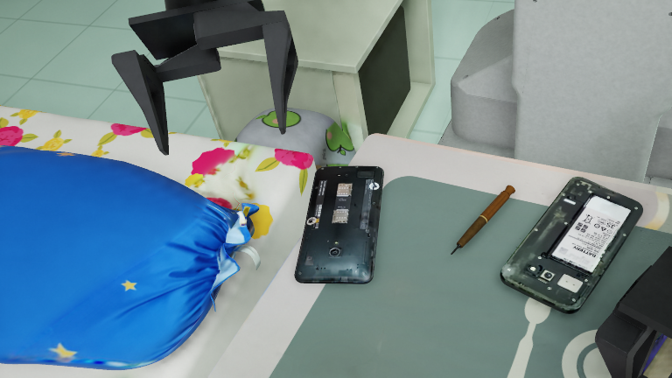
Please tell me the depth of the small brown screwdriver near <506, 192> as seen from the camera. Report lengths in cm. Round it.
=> 61 centimeters
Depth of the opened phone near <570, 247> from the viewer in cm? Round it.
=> 56 centimeters
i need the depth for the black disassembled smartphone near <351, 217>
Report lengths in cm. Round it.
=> 62 centimeters
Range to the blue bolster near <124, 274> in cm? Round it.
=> 66 centimeters
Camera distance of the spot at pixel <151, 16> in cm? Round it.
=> 49 centimeters
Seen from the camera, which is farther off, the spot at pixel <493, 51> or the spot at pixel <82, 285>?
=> the spot at pixel <493, 51>
